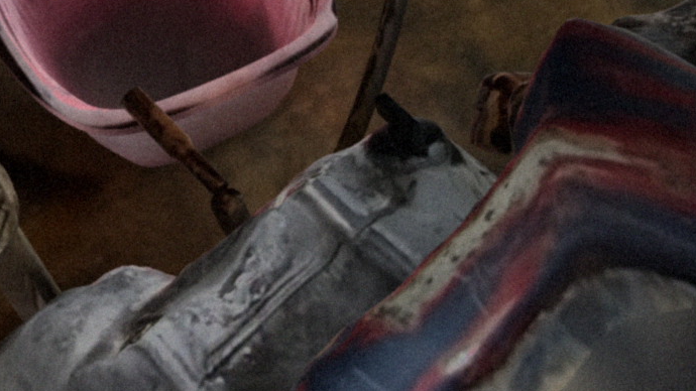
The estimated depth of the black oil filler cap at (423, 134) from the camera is 23.6 in.
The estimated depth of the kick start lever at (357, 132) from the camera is 28.4 in.
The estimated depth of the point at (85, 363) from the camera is 22.8 in.
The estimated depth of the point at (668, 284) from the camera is 17.9 in.
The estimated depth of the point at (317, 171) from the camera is 24.0 in.
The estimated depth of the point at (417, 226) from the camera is 23.4 in.
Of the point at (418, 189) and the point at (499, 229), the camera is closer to the point at (499, 229).
